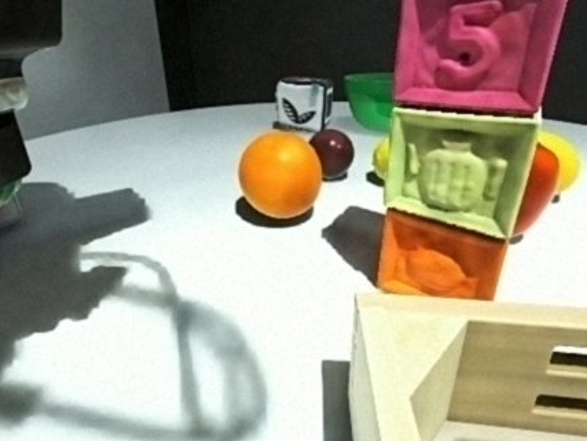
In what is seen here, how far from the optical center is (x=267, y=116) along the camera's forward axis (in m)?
0.60

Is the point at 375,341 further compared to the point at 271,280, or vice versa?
the point at 271,280

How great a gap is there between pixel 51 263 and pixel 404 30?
255mm

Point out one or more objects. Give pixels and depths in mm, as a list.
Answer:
- orange fruit [267, 179]: 219 mm
- pink block [476, 37]: 112 mm

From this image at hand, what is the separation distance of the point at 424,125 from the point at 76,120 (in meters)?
0.79

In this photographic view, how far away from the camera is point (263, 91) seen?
94.6 centimetres

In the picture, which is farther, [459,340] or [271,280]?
[271,280]

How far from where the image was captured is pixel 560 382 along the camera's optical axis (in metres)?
0.12

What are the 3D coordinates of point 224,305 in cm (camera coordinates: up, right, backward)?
(-4.1, -4.0, -18.5)

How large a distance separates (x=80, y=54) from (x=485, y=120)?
32.34 inches

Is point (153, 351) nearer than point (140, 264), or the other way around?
point (153, 351)

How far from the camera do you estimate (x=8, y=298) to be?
7.23 inches

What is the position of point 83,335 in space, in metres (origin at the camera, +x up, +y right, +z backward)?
(-0.053, -0.108, -0.166)

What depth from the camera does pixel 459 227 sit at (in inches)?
6.12

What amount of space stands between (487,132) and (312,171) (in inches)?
4.71

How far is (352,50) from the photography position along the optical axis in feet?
2.62

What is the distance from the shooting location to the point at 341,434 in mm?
137

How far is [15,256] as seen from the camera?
21.5 cm
